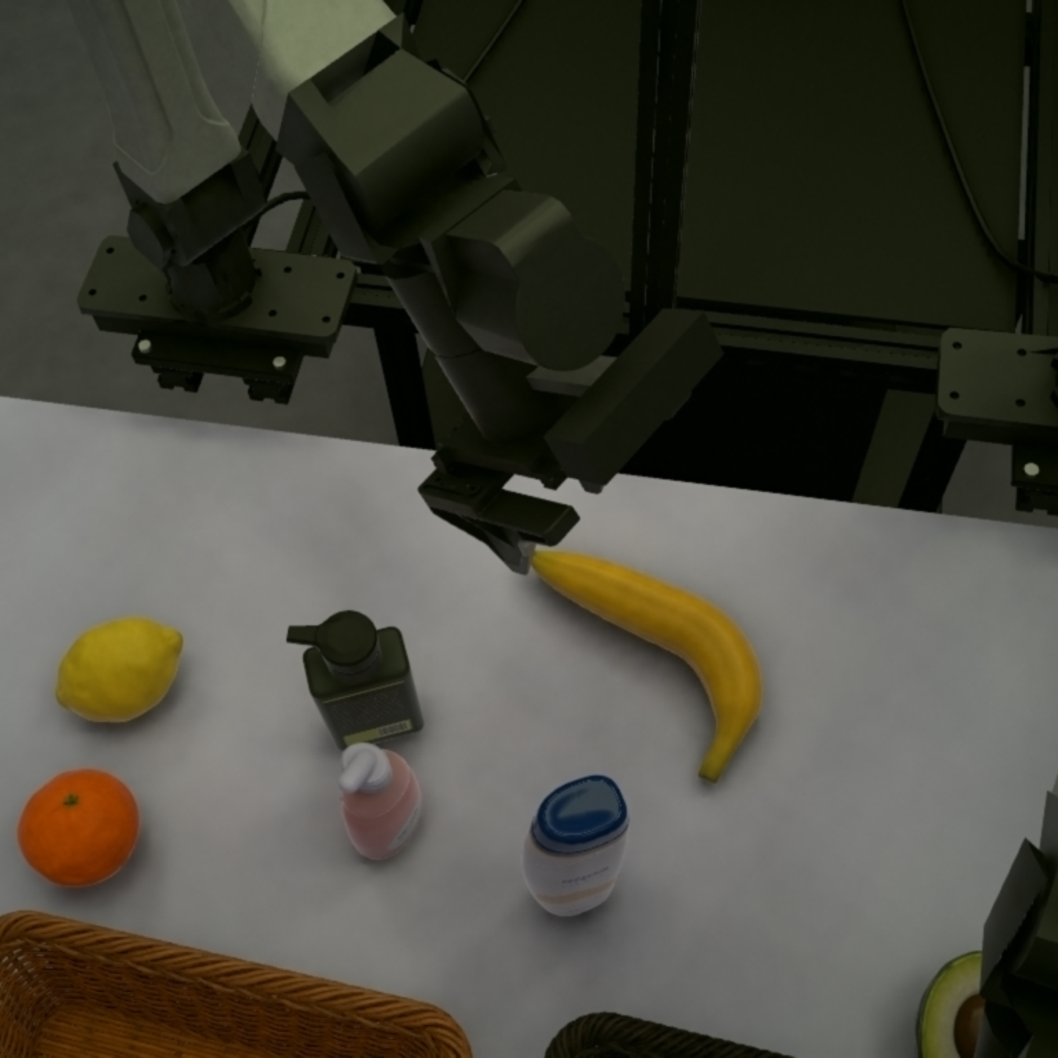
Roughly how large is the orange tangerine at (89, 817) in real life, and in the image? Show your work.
True span ~ 7.3 cm
Edges: (36, 871), (124, 784)
Apparent span = sqrt((124 - 36)**2 + (871 - 784)**2) = 124 px
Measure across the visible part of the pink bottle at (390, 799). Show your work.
True span ~ 5.4 cm
Edges: (351, 841), (414, 775)
Apparent span = sqrt((414 - 351)**2 + (841 - 775)**2) = 91 px
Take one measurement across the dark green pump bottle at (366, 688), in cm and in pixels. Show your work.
True span ~ 6.0 cm
Edges: (315, 702), (413, 676)
Apparent span = sqrt((413 - 315)**2 + (702 - 676)**2) = 101 px
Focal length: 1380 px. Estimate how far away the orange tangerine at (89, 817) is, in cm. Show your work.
Depth = focal length * true span / apparent span = 1380 * 7.3 / 124 = 81.2 cm
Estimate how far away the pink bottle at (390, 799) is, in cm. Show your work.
Depth = focal length * true span / apparent span = 1380 * 5.4 / 91 = 81.9 cm
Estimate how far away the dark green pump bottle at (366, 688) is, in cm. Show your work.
Depth = focal length * true span / apparent span = 1380 * 6.0 / 101 = 82.0 cm
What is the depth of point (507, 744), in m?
0.885
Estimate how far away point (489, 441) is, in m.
0.697
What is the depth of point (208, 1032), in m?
0.811
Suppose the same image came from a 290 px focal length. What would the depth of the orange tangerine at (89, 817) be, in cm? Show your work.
Depth = focal length * true span / apparent span = 290 * 7.3 / 124 = 17.1 cm
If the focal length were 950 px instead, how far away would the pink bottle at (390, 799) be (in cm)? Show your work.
Depth = focal length * true span / apparent span = 950 * 5.4 / 91 = 56.4 cm
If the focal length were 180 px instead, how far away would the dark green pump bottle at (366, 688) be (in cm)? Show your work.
Depth = focal length * true span / apparent span = 180 * 6.0 / 101 = 10.7 cm
